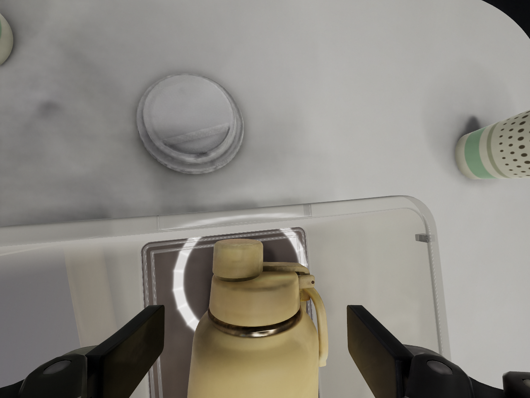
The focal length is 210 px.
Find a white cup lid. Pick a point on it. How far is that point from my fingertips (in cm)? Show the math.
Where the fingertips would meet: at (256, 312), depth ≈ 11.0 cm
White cup lid: at (192, 127), depth ≈ 17.5 cm
Ahead = object depth - fingertip depth = 17.5 - 11.0 = 6.5 cm
Right of the fingertips ≈ -5.7 cm
Down from the fingertips ≈ -12.1 cm
Straight-line distance = √(ahead² + right² + down²) = √(6.5² + (-5.7)² + (-12.1)²) = 14.9 cm
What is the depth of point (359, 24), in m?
0.240
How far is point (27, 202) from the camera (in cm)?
16.3
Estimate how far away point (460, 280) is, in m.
0.256
